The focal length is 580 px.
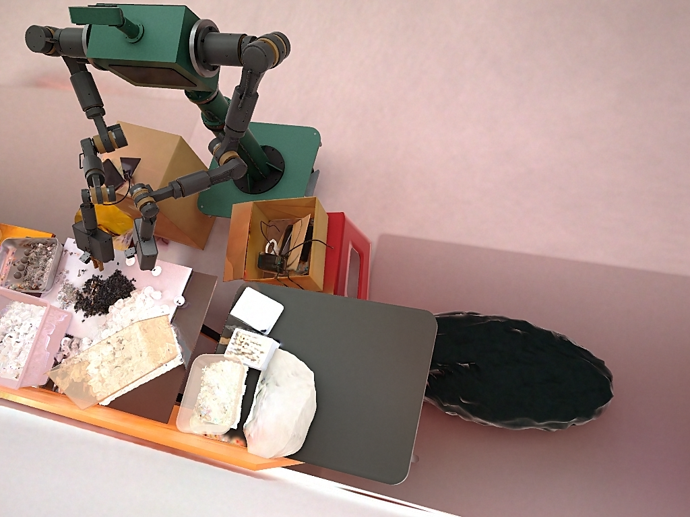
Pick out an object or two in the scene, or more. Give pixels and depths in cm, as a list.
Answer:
- red plastic stool [337,260]: 219.6 cm
- black sack [508,369]: 202.5 cm
- tilted translucent plastic bin [87,388]: 156.7 cm
- pink plastic bin [32,366]: 179.8 cm

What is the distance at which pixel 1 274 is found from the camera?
2063 mm

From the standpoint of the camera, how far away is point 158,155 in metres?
2.470

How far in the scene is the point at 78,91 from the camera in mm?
1983

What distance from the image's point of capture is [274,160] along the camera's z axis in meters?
2.626

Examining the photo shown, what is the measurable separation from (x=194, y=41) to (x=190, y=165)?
0.960 meters

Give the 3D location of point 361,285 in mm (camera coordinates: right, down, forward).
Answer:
(70, 115, 2458)

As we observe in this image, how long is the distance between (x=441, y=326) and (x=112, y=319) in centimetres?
114.9

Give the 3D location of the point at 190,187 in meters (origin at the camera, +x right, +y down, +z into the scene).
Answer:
(-0.463, -0.213, 1.740)

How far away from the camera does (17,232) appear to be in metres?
2.450

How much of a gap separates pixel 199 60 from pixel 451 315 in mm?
1258

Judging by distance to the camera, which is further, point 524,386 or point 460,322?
point 460,322

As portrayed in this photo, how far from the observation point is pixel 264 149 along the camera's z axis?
8.723 ft

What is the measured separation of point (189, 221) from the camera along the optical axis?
2.662 metres

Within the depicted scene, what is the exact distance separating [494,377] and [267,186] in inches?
49.74

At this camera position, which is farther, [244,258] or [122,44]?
[244,258]

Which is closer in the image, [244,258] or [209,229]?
[244,258]

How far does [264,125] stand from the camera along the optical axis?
2.726m
